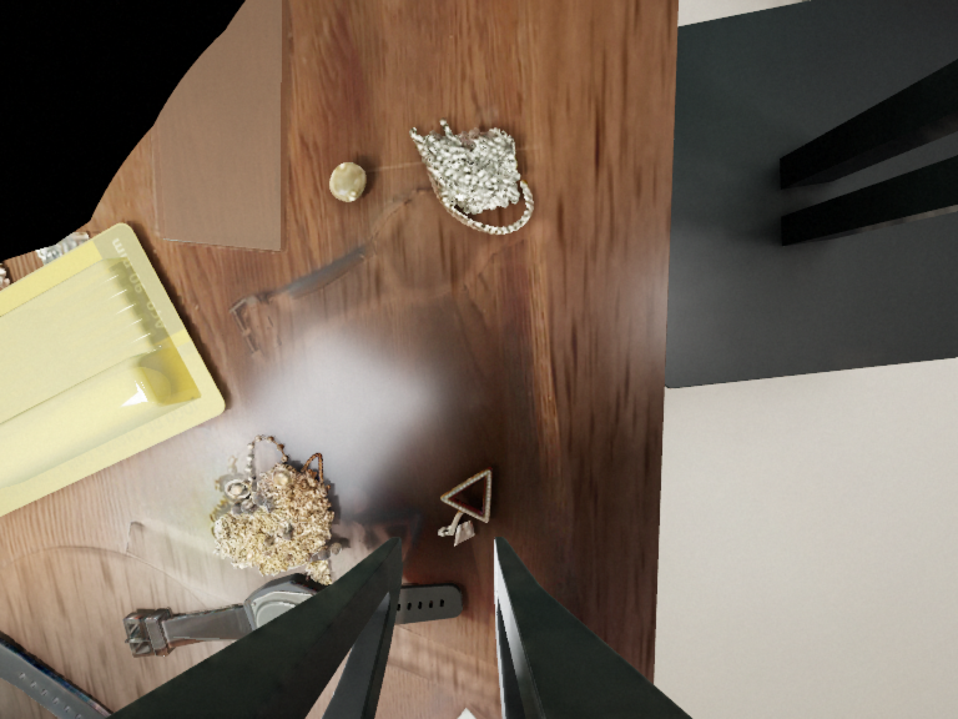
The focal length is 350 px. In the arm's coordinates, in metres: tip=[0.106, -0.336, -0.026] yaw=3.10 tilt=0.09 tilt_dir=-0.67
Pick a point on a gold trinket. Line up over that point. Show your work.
Gold trinket: at (347, 190)
Going straight down, the gripper lands at: (464, 485)
Error right in the image ~ -0.041 m
Error up in the image ~ 0.118 m
Image right, in the arm's axes = (cos(yaw), sin(yaw)) = (cos(3.10), sin(3.10)) = (-0.999, 0.042)
Image up, in the arm's axes = (-sin(yaw), cos(yaw)) = (-0.042, -0.999)
Move = error right * image right + error up * image up = -0.041 * (-0.999, 0.042) + 0.118 * (-0.042, -0.999) = (0.036, -0.120) m
Goal = tip + move = (0.106, -0.336) + (0.036, -0.120) = (0.142, -0.456) m
Distance to move = sqrt(0.036**2 + (-0.120)**2) = 0.125 m
Lined up to begin with (within 0.02 m)? 0.125 >= 0.02, so no
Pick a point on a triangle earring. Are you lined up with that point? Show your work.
Triangle earring: at (467, 528)
Going straight down, the gripper lands at: (464, 485)
Error right in the image ~ 0.002 m
Error up in the image ~ -0.017 m
Image right, in the arm's axes = (cos(yaw), sin(yaw)) = (cos(3.10), sin(3.10)) = (-0.999, 0.042)
Image up, in the arm's axes = (-sin(yaw), cos(yaw)) = (-0.042, -0.999)
Move = error right * image right + error up * image up = 0.002 * (-0.999, 0.042) + (-0.017) * (-0.042, -0.999) = (-0.001, 0.017) m
Goal = tip + move = (0.106, -0.336) + (-0.001, 0.017) = (0.105, -0.319) m
Distance to move = sqrt((-0.001)**2 + 0.017**2) = 0.017 m
Lined up (within 0.02 m)? 0.017 < 0.02, so yes
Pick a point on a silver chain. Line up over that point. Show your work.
Silver chain: at (462, 164)
Going straight down, the gripper lands at: (464, 485)
Error right in the image ~ 0.002 m
Error up in the image ~ 0.126 m
Image right, in the arm's axes = (cos(yaw), sin(yaw)) = (cos(3.10), sin(3.10)) = (-0.999, 0.042)
Image up, in the arm's axes = (-sin(yaw), cos(yaw)) = (-0.042, -0.999)
Move = error right * image right + error up * image up = 0.002 * (-0.999, 0.042) + 0.126 * (-0.042, -0.999) = (-0.007, -0.126) m
Goal = tip + move = (0.106, -0.336) + (-0.007, -0.126) = (0.099, -0.462) m
Distance to move = sqrt((-0.007)**2 + (-0.126)**2) = 0.126 m
Lined up to begin with (within 0.02 m)? 0.126 >= 0.02, so no
